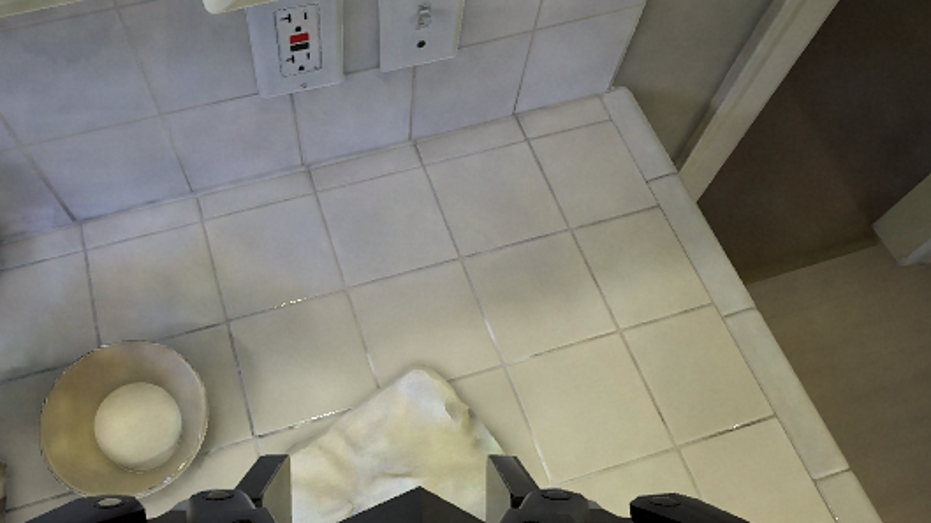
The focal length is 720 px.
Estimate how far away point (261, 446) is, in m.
0.599
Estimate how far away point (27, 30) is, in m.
0.496
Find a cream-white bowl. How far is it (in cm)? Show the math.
Position in the image: (73, 405)
Edges: (39, 419), (207, 419)
Span in pixels = 207 - 39 = 168 px
Actual span ≈ 12.4 cm
Depth = focal length × actual span / span in pixels = 720 × 12.4 / 168 = 53.1 cm
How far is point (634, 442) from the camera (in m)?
0.605
